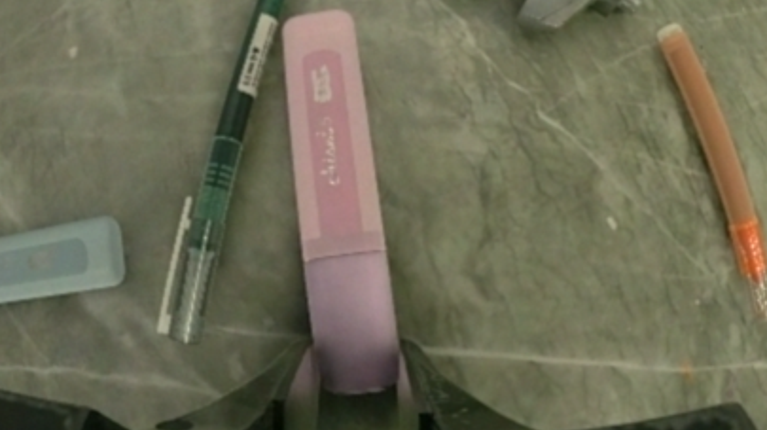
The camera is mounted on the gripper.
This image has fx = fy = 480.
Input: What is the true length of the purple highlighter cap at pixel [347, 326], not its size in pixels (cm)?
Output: Somewhere around 3.9 cm.
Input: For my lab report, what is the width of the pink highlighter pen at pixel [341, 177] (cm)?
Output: It's about 2.3 cm across.
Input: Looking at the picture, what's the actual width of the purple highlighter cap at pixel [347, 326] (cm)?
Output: About 2.3 cm.
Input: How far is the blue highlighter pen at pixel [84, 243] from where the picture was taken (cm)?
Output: Looks like 13.9 cm.
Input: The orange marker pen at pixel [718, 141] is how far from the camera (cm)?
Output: The depth is 14.6 cm.
